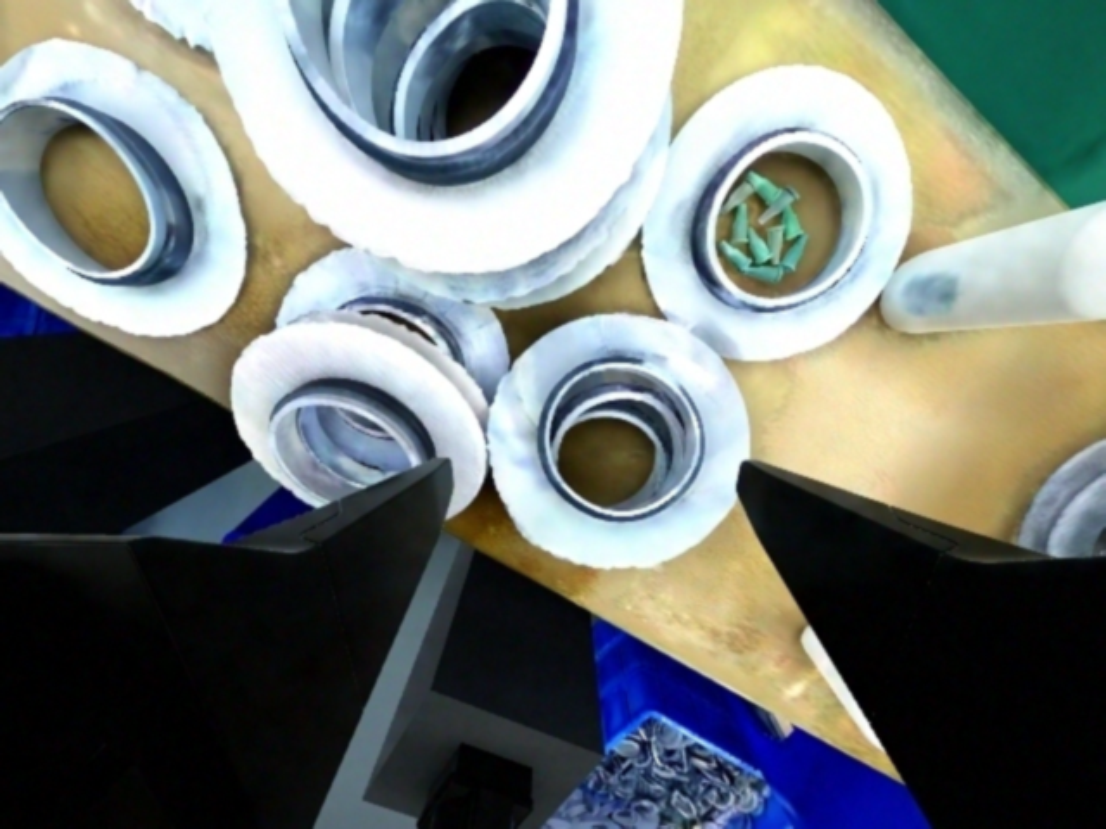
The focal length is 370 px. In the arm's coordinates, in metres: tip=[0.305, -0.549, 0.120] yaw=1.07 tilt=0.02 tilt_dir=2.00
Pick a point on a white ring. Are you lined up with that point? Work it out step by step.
White ring: at (270, 391)
Spot straight below the gripper: (579, 406)
Error right in the image ~ -0.129 m
Error up in the image ~ 0.013 m
Image right, in the arm's axes = (cos(yaw), sin(yaw)) = (cos(1.07), sin(1.07)) = (0.480, 0.877)
Image up, in the arm's axes = (-sin(yaw), cos(yaw)) = (-0.877, 0.480)
Move = error right * image right + error up * image up = -0.129 * (0.480, 0.877) + 0.013 * (-0.877, 0.480) = (-0.073, -0.107) m
New position = tip + move = (0.305, -0.549) + (-0.073, -0.107) = (0.232, -0.656) m
Length of the move = sqrt((-0.073)**2 + (-0.107)**2) = 0.130 m
Lined up (within 0.02 m)? 0.130 >= 0.02, so no
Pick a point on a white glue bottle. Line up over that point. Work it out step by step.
White glue bottle: at (978, 291)
Spot straight below the gripper: (579, 406)
Error right in the image ~ 0.134 m
Error up in the image ~ 0.051 m
Image right, in the arm's axes = (cos(yaw), sin(yaw)) = (cos(1.07), sin(1.07)) = (0.480, 0.877)
Image up, in the arm's axes = (-sin(yaw), cos(yaw)) = (-0.877, 0.480)
Move = error right * image right + error up * image up = 0.134 * (0.480, 0.877) + 0.051 * (-0.877, 0.480) = (0.020, 0.142) m
New position = tip + move = (0.305, -0.549) + (0.020, 0.142) = (0.325, -0.407) m
Length of the move = sqrt(0.020**2 + 0.142**2) = 0.143 m
Lined up before the move (within 0.02 m)? 0.143 >= 0.02, so no
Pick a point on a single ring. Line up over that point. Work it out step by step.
Single ring: at (690, 296)
Spot straight below the gripper: (579, 406)
Error right in the image ~ 0.050 m
Error up in the image ~ 0.049 m
Image right, in the arm's axes = (cos(yaw), sin(yaw)) = (cos(1.07), sin(1.07)) = (0.480, 0.877)
Image up, in the arm's axes = (-sin(yaw), cos(yaw)) = (-0.877, 0.480)
Move = error right * image right + error up * image up = 0.050 * (0.480, 0.877) + 0.049 * (-0.877, 0.480) = (-0.019, 0.067) m
New position = tip + move = (0.305, -0.549) + (-0.019, 0.067) = (0.286, -0.482) m
Length of the move = sqrt((-0.019)**2 + 0.067**2) = 0.070 m
Lined up before the move (within 0.02 m)? 0.070 >= 0.02, so no
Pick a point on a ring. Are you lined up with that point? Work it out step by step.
Ring: at (171, 177)
Spot straight below the gripper: (579, 406)
Error right in the image ~ -0.168 m
Error up in the image ~ 0.097 m
Image right, in the arm's axes = (cos(yaw), sin(yaw)) = (cos(1.07), sin(1.07)) = (0.480, 0.877)
Image up, in the arm's axes = (-sin(yaw), cos(yaw)) = (-0.877, 0.480)
Move = error right * image right + error up * image up = -0.168 * (0.480, 0.877) + 0.097 * (-0.877, 0.480) = (-0.166, -0.101) m
New position = tip + move = (0.305, -0.549) + (-0.166, -0.101) = (0.139, -0.650) m
Length of the move = sqrt((-0.166)**2 + (-0.101)**2) = 0.194 m
Lined up (within 0.02 m)? 0.194 >= 0.02, so no
